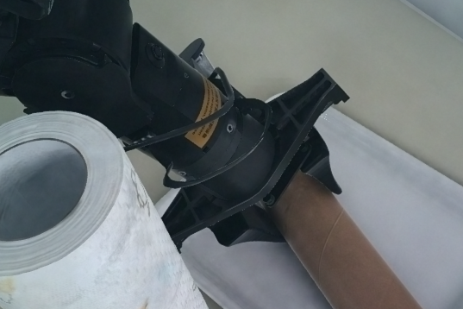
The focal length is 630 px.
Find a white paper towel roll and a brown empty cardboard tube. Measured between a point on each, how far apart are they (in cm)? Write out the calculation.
White paper towel roll: at (81, 251), depth ≈ 23.9 cm
Brown empty cardboard tube: at (372, 298), depth ≈ 41.1 cm
Difference in the image plane ≈ 14.2 cm
Depth difference = 41.1 − 23.9 = 17.2 cm
Total distance = √(difference in the image plane² + depth difference²) = √(14.2² + 17.2²) = 22.3 cm
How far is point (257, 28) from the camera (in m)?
0.642
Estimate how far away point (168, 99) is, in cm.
32.8
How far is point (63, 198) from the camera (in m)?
0.306
